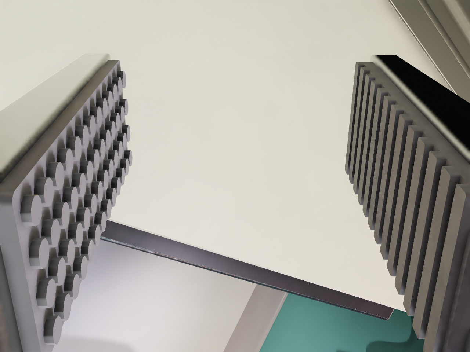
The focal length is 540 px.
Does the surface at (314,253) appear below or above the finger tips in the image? In the image, the surface at (314,253) is below the finger tips.
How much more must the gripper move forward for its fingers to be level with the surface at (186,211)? Still 10.3 cm.
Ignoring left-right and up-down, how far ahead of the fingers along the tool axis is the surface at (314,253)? 13.2 cm ahead.
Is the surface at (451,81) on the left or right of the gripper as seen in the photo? Should be right.
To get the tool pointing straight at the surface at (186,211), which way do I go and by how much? Roughly 2.1 cm left and 7.8 cm down.
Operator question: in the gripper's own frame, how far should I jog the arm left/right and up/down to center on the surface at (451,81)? It's 10.3 cm right and 3.7 cm down.
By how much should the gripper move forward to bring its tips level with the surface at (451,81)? 15.7 cm from the fingertips.
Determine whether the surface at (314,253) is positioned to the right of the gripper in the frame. Yes.
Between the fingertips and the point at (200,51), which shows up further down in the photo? In the photo, the fingertips appear further down.
